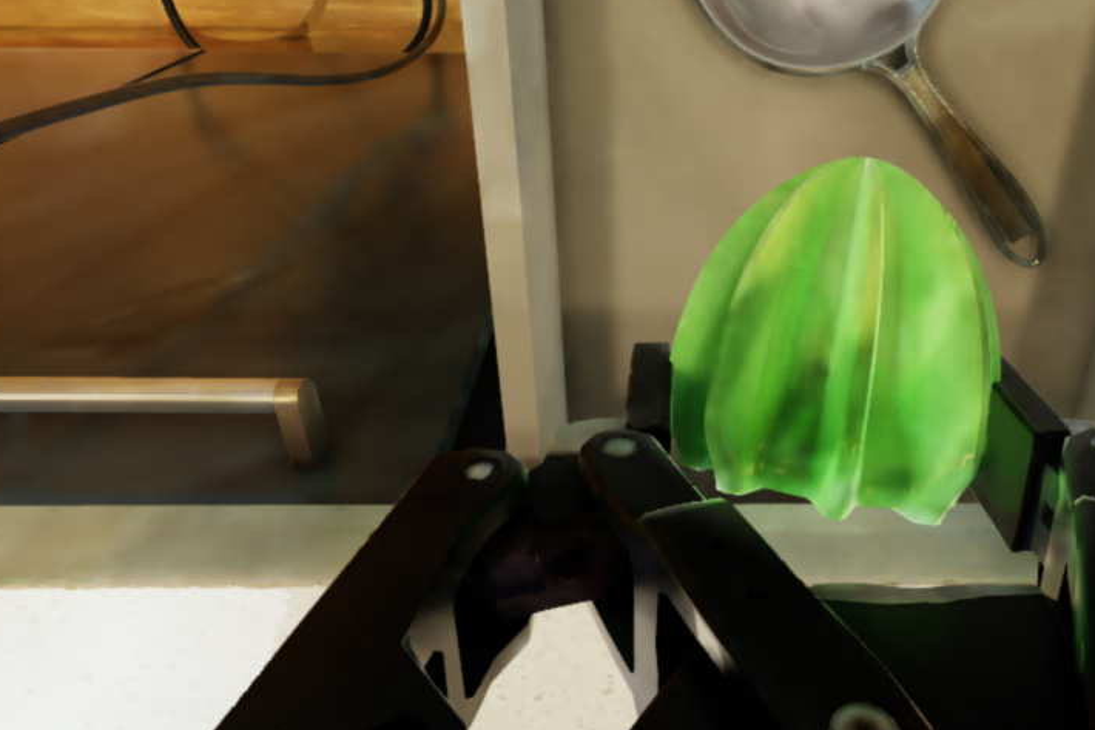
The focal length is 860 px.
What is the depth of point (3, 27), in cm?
103.3
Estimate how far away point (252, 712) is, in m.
0.08
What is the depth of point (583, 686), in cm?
26.7
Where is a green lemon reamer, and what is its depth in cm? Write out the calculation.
Pixel: (849, 358)
Endpoints: (810, 501), (873, 159)
Size in the image = √((873 - 810)² + (501 - 159)²) = 348 px
Real size ≈ 5.5 cm
Distance from the camera = focal length × real size / size in the image = 860 × 5.5 / 348 = 13.6 cm
